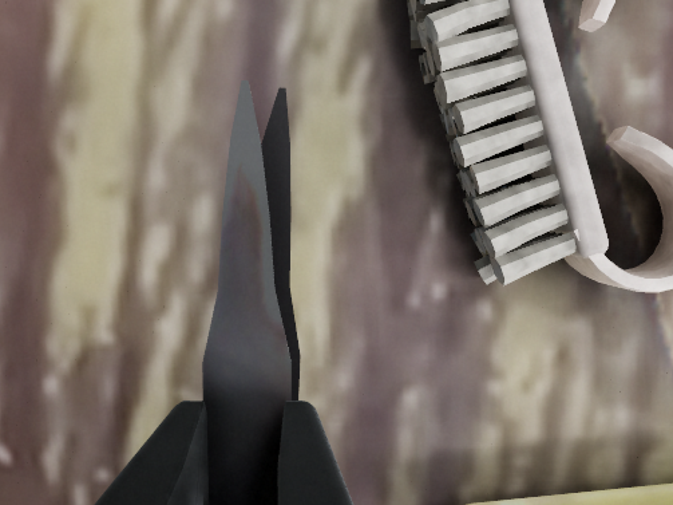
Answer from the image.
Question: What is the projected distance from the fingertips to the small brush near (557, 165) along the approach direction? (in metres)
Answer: 0.035 metres

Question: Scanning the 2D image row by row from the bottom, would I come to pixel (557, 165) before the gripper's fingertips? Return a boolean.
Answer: false

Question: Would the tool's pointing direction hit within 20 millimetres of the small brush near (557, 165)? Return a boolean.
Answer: false

